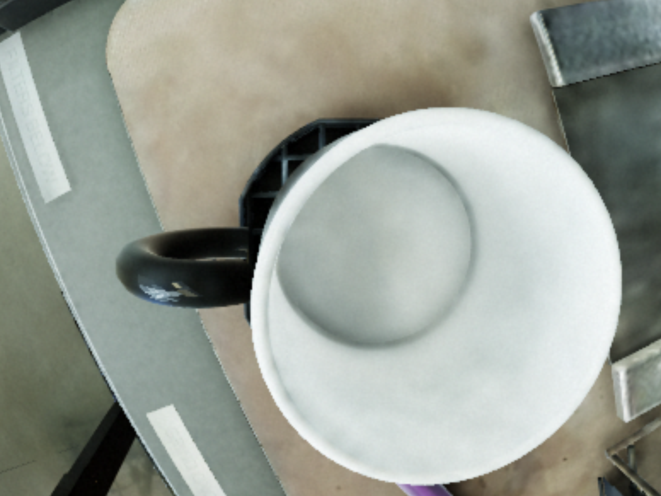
Query: From where this photo was taken, how far away is the mug located at (x=460, y=239)? Answer in a sentence.
Result: The estimated depth of the mug located at (x=460, y=239) from the camera is 192 mm.
Query: From where this photo was taken, how far away is pixel (x=649, y=135)? Answer in a sentence.
Result: The estimated depth of pixel (x=649, y=135) from the camera is 211 mm.
Query: From where this photo was taken, how far away is pixel (x=454, y=46)? Answer in a sentence.
Result: The estimated depth of pixel (x=454, y=46) from the camera is 206 mm.
Query: From where this photo was taken, how far away is pixel (x=554, y=445)? Answer in a sentence.
Result: The estimated depth of pixel (x=554, y=445) from the camera is 240 mm.
Query: From where this photo was taken, how far away is pixel (x=298, y=96)? Answer in a sentence.
Result: The estimated depth of pixel (x=298, y=96) from the camera is 204 mm.
Query: From where this photo was taken, how far away is pixel (x=500, y=45)? Answer in a sentence.
Result: The estimated depth of pixel (x=500, y=45) from the camera is 207 mm.
Query: Quick check: how far is pixel (x=454, y=46) from the mug located at (x=460, y=239)? Answer in a sentence.
Result: The mug located at (x=460, y=239) lies at a distance from pixel (x=454, y=46) of about 85 mm.
Query: distance camera pixel (x=585, y=125)
Answer in a sentence.
Result: In this image, the depth of pixel (x=585, y=125) is roughly 208 mm.
